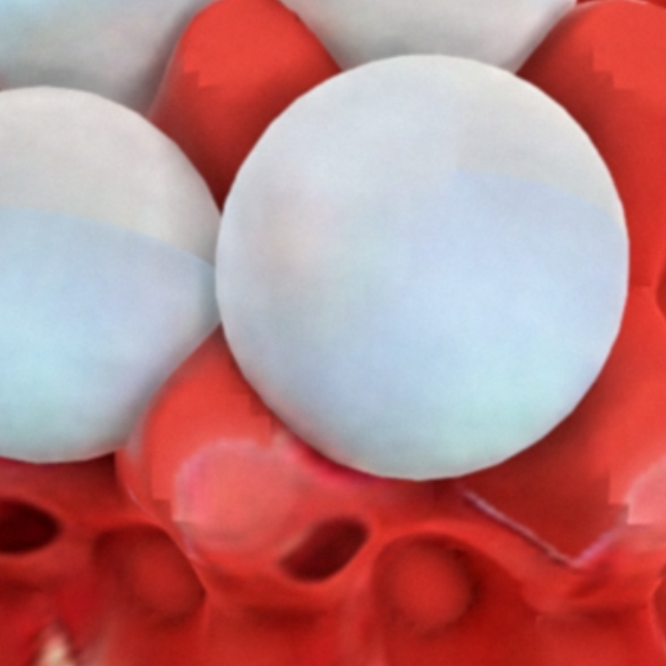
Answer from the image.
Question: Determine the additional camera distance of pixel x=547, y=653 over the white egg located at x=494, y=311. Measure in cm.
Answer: 2.8

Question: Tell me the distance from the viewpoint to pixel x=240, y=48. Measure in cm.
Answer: 6.8

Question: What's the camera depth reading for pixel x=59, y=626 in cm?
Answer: 8.9

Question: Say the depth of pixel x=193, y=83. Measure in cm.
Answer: 7.0

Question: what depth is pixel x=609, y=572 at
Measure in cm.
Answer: 6.5

